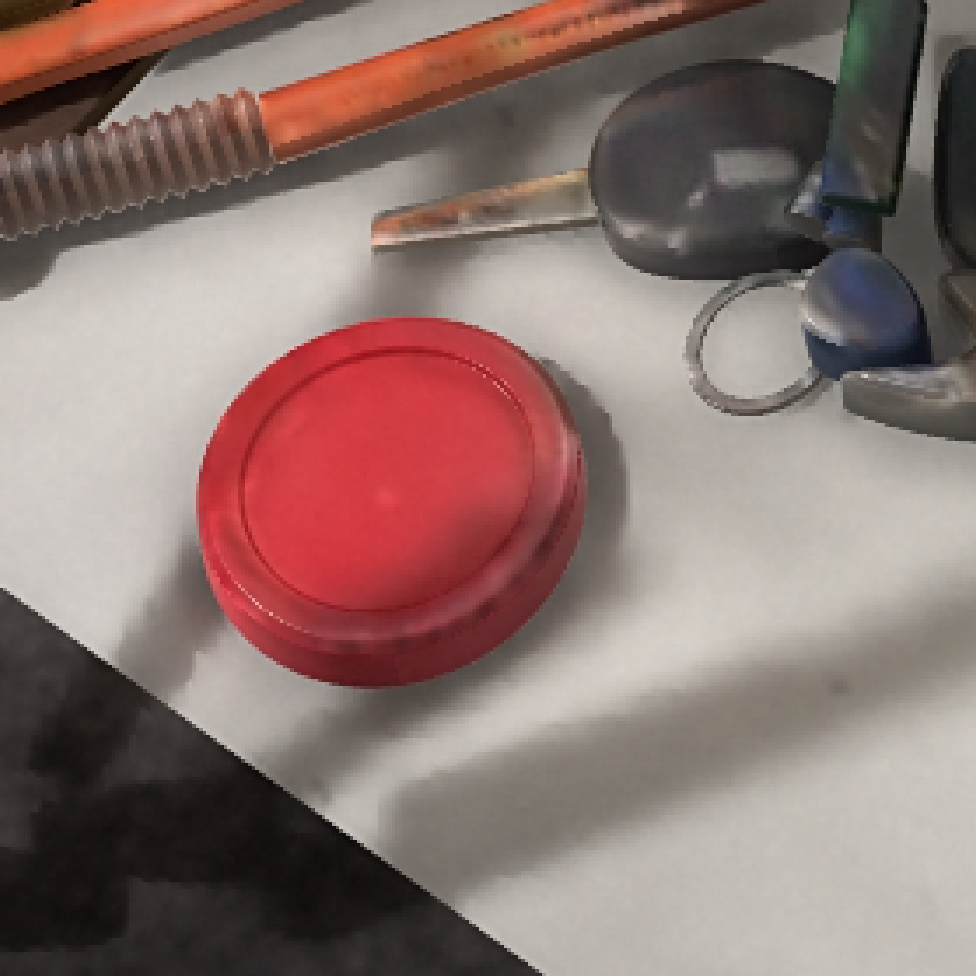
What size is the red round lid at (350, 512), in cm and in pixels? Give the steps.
True size ≈ 6.8 cm
Endpoints: (203, 549), (583, 454)
Size in pixels = sqrt((583 - 203)^2 + (549 - 454)^2) = 392 px
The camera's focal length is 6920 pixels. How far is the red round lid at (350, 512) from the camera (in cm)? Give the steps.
Depth = focal length * true size / size in pixels = 6920 * 6.8 / 392 = 120.0 cm
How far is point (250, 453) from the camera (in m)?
1.21
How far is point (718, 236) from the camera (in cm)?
123.7
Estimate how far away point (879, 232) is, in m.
1.23
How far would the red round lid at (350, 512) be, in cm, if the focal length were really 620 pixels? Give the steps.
Depth = focal length * true size / size in pixels = 620 * 6.8 / 392 = 10.8 cm
